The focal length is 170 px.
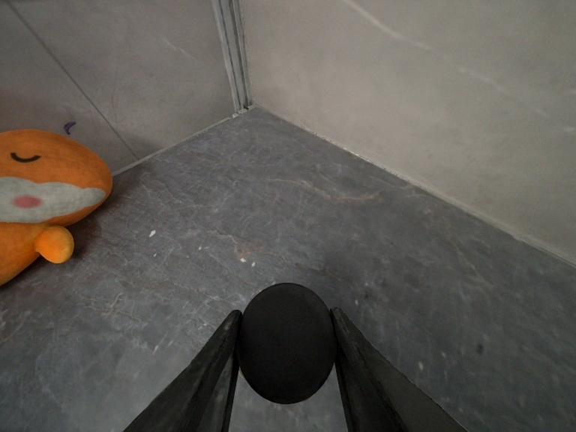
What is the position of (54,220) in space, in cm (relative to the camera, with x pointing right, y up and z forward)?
(-26.9, -0.6, 20.1)

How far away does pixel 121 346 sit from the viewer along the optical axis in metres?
0.168

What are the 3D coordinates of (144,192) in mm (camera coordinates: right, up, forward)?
(-222, 37, 270)

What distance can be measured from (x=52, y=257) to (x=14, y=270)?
0.032m

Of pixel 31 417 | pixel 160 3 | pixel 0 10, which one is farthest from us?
pixel 160 3

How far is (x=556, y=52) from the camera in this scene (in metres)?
0.159

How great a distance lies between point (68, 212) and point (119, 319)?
14.2 cm

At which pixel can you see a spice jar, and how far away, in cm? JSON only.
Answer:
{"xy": [282, 335], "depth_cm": 7.9}

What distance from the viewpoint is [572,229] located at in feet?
0.727

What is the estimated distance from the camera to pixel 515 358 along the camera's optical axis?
167 mm

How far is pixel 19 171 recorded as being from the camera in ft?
0.580

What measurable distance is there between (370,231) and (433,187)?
164 mm

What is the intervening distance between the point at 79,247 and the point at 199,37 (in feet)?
1.350

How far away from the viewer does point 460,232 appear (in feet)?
0.786

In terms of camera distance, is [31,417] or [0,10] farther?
[0,10]

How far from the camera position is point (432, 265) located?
21.5 centimetres

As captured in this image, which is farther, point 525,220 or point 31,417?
point 525,220

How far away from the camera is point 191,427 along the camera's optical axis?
0.044 m
